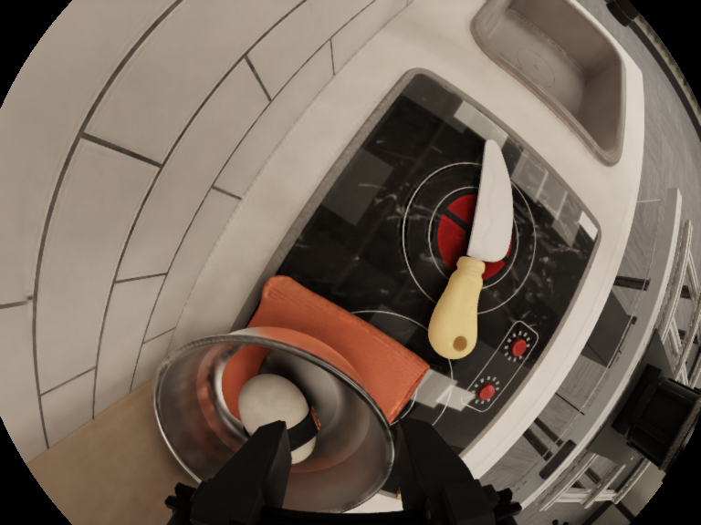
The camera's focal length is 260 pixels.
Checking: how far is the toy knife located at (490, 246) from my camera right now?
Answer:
13.5 cm
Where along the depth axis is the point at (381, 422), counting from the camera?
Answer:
9.0 cm
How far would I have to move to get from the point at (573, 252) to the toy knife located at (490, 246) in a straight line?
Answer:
8.2 cm
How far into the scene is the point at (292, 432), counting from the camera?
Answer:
11.3 cm
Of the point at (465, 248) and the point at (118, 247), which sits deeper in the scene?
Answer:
The point at (465, 248)
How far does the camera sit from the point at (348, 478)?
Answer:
11.2 cm
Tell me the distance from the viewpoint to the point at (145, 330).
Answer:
11.1 cm
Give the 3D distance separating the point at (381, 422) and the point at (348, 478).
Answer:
6.4 cm
